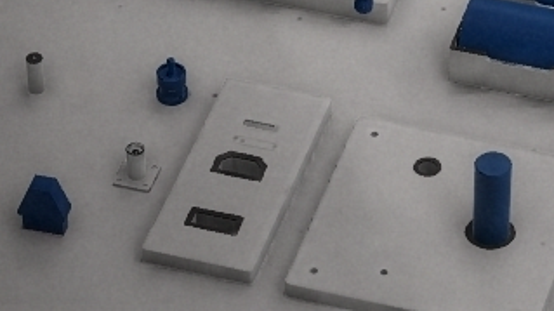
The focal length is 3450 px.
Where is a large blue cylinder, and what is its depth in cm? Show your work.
Pixel: (530, 42)
Edge pixels: (522, 64), (534, 5)
Size in the image = √((534 - 522)² + (64 - 5)²) = 60 px
Real size ≈ 2.8 cm
Distance = focal length · real size / size in the image = 3450 · 2.8 / 60 = 161.0 cm
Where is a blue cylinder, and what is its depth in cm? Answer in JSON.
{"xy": [488, 207], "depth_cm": 148.8}
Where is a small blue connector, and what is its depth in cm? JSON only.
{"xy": [172, 84], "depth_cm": 157.2}
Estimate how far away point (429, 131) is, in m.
1.557
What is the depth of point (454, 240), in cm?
150.3
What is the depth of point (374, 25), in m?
1.627
